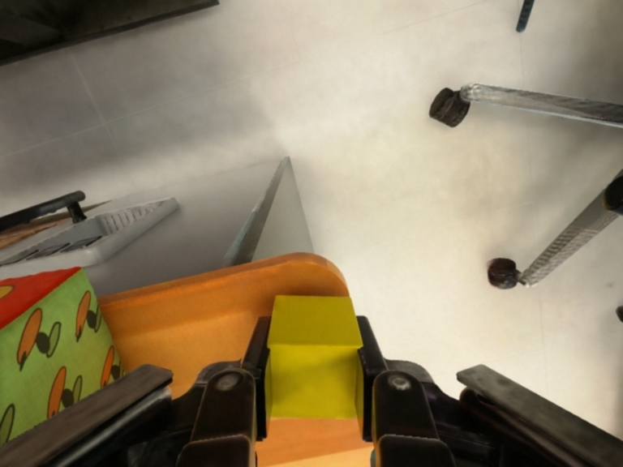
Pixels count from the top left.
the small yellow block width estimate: 1.0 in
